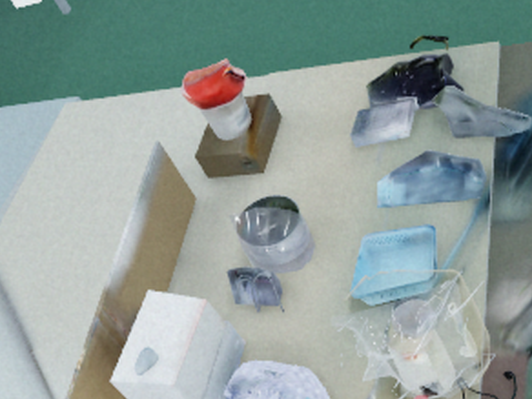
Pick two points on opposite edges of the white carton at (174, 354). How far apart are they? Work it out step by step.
Actual span ≈ 25.8 cm
Opposite edges: (127, 337), (210, 367)
Span in pixels = √((210 − 127)² + (367 − 337)²) = 88 px
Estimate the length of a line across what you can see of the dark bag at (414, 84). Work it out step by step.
Actual span ≈ 30.0 cm
Opposite edges: (368, 98), (449, 75)
Span in pixels = √((449 − 368)² + (98 − 75)²) = 84 px
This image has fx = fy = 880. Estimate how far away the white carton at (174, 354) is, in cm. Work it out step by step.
Depth = focal length × actual span / span in pixels = 880 × 25.8 / 88 = 258.0 cm
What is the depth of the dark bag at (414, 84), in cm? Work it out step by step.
Depth = focal length × actual span / span in pixels = 880 × 30.0 / 84 = 314.3 cm
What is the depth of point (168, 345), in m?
2.488
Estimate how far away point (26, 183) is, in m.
3.805
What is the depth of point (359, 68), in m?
3.416
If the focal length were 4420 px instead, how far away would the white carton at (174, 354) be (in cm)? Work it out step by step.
Depth = focal length × actual span / span in pixels = 4420 × 25.8 / 88 = 1295.9 cm
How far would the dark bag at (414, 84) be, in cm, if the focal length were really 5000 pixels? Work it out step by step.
Depth = focal length × actual span / span in pixels = 5000 × 30.0 / 84 = 1785.7 cm
